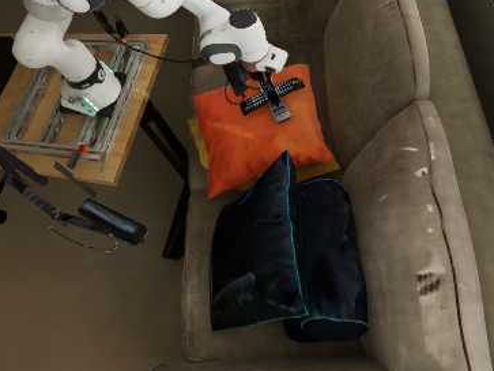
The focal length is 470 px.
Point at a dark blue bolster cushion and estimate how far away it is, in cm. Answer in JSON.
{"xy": [331, 278], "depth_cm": 110.9}
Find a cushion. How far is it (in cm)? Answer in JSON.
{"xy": [388, 25], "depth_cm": 128.4}
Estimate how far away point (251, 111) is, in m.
1.50
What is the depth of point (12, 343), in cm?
215.7
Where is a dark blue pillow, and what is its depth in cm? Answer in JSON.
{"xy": [264, 216], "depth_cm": 122.4}
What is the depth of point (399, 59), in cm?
122.3
